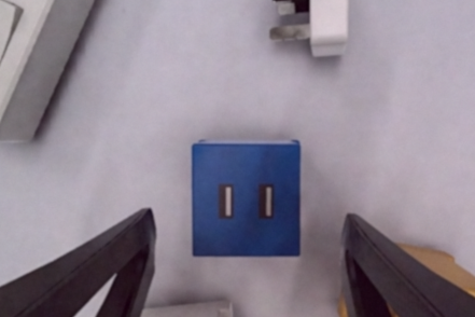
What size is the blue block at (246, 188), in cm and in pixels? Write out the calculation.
Physical size ≈ 4.7 cm
Opposite edges: (246, 139), (246, 256)
Size in pixels = 256 − 139 = 117 px
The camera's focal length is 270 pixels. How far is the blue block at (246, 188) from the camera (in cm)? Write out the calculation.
Distance from the camera = focal length × physical size ÷ size in pixels = 270 × 4.7 ÷ 117 = 10.8 cm
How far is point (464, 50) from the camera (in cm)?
15.2
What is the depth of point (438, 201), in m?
0.155
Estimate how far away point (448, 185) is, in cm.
15.4
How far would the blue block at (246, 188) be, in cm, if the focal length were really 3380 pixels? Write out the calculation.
Distance from the camera = focal length × physical size ÷ size in pixels = 3380 × 4.7 ÷ 117 = 135.8 cm
